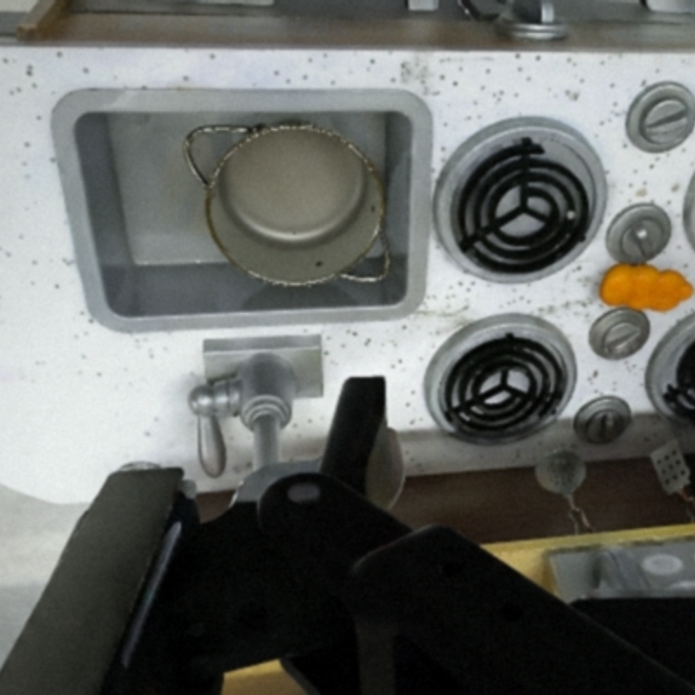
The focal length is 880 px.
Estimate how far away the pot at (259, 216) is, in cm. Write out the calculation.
Actual span ≈ 13.0 cm
Edge pixels: (205, 210), (383, 189)
Span in pixels = √((383 - 205)² + (210 - 189)²) = 179 px
Distance = focal length × actual span / span in pixels = 880 × 13.0 / 179 = 63.9 cm
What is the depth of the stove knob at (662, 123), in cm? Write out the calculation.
Actual span ≈ 3.4 cm
Edge pixels: (648, 138), (682, 104)
Span in pixels = √((682 - 648)² + (138 - 104)²) = 48 px
Distance = focal length × actual span / span in pixels = 880 × 3.4 / 48 = 62.3 cm
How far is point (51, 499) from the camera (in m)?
0.744
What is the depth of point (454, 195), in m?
0.649
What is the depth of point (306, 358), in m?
0.692
